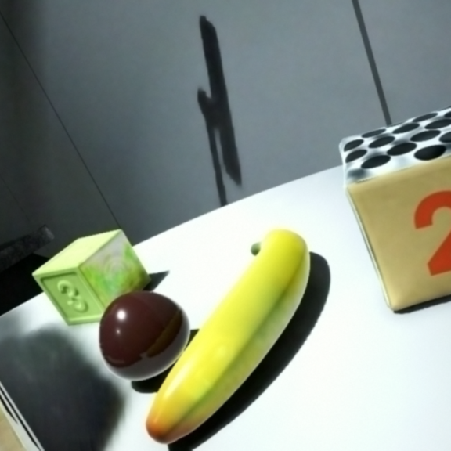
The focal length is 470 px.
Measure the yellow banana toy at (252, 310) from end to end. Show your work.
Actual size ≈ 14.4 cm
Edge pixels: (166, 444), (301, 236)
Size in pixels = √((301 - 166)² + (444 - 236)²) = 248 px
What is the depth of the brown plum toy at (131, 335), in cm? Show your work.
Actual size ≈ 5.0 cm
Edge pixels: (98, 335), (189, 335)
Size in pixels = 189 - 98 = 91 px
Distance from the camera = focal length × actual size / size in pixels = 470 × 5.0 / 91 = 25.8 cm
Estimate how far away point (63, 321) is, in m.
0.401
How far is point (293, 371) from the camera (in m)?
0.239
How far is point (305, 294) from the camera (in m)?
0.299
